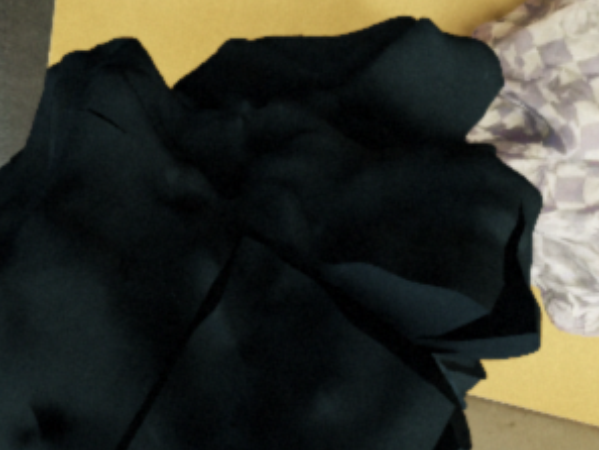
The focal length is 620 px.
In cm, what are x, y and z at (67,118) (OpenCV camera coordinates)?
(-6.3, -2.9, 16.9)

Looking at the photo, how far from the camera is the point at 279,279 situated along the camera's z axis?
0.168 m

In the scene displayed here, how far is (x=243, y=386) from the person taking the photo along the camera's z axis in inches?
5.77

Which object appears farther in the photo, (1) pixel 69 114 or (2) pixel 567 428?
(2) pixel 567 428

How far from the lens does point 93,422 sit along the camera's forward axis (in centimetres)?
14.5

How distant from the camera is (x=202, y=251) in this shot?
156 millimetres

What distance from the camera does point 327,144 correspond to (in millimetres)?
195

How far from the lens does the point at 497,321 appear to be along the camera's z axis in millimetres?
164

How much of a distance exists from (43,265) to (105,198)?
0.026m

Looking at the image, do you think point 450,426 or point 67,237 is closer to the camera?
point 67,237

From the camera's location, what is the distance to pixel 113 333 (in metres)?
0.138

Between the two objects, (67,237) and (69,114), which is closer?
(67,237)

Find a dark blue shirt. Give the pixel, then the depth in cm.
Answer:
[293,206], 17.5 cm

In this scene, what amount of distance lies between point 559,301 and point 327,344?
342 millimetres

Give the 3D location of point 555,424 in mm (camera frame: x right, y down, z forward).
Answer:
(272, 215, 664)

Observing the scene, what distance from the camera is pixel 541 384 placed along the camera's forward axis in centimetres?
63.5

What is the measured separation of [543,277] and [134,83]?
354 mm

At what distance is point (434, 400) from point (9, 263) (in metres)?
0.103
